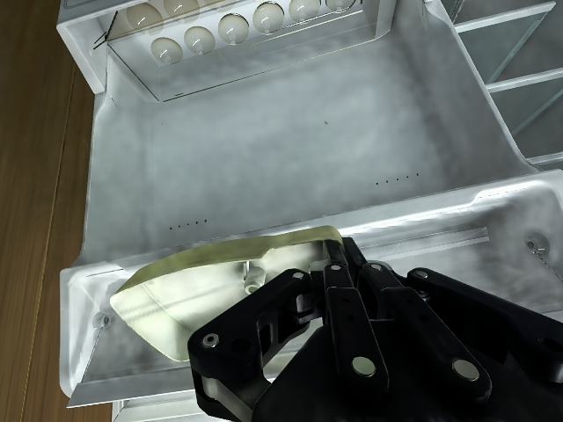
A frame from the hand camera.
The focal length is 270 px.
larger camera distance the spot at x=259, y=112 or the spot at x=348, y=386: the spot at x=259, y=112
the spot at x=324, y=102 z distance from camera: 398 millimetres
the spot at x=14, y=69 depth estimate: 765 millimetres
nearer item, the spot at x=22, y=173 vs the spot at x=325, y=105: the spot at x=325, y=105
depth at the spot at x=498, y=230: 272 millimetres
